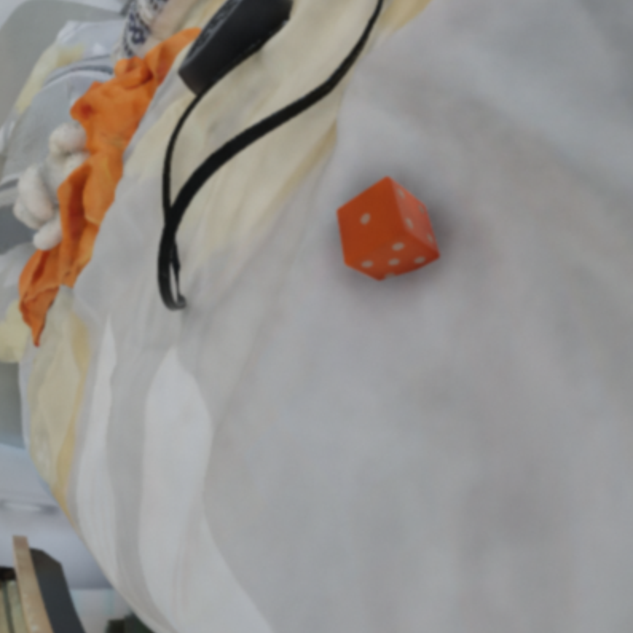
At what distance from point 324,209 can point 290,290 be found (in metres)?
0.023

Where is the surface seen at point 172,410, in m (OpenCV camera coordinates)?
(-0.061, 0.040, 0.167)

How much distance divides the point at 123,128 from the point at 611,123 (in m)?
0.495

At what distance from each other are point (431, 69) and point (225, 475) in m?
0.122

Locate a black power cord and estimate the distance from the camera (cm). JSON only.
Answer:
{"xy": [236, 144], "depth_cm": 12.4}

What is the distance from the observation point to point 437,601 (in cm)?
6.6

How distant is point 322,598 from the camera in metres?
0.088

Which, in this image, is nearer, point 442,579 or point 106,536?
point 442,579

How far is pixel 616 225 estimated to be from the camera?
0.059 m

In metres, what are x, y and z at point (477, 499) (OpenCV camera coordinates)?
(0.030, 0.035, 0.070)

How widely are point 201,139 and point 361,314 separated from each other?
0.638ft

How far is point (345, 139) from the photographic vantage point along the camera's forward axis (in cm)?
11.2

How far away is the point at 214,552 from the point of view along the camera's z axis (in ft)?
0.338

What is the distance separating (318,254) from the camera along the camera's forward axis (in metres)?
0.104

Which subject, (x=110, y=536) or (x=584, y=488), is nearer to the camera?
(x=584, y=488)

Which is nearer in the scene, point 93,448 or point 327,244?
point 327,244

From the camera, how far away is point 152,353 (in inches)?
8.42

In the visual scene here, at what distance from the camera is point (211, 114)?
22.1cm

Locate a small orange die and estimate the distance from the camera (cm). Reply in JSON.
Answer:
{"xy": [397, 235], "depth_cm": 8.1}
